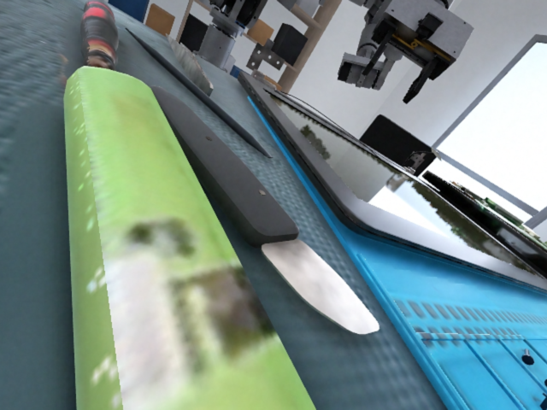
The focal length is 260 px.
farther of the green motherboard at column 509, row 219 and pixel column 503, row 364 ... The green motherboard at column 509, row 219.
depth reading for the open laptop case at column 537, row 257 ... 0.324 metres.
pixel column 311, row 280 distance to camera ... 0.063 metres.
